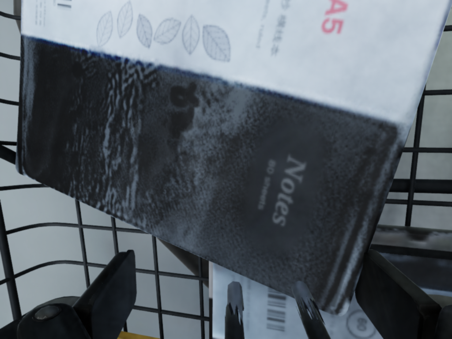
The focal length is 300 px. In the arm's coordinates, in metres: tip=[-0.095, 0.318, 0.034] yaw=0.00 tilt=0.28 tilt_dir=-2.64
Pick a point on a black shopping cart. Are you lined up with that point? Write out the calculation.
Black shopping cart: pixel (13, 303)
Where the gripper would land: (248, 244)
Offset right in the image: about -0.142 m
Offset up in the image: about -0.055 m
Image right, in the arm's axes = (cos(yaw), sin(yaw)) = (cos(0.00), sin(0.00)) = (1.000, 0.000)
Image up, in the arm's axes = (-sin(yaw), cos(yaw)) = (0.000, 1.000)
Move = offset right * image right + offset up * image up = -0.142 * (1.000, 0.000) + (-0.055) * (0.000, 1.000) = (-0.142, -0.055) m
Target = tip + move = (-0.095, 0.318) + (-0.142, -0.055) = (-0.237, 0.263) m
Length of the move = sqrt((-0.142)^2 + (-0.055)^2) = 0.152 m
Lined up (within 0.02 m)? 0.152 >= 0.02, so no
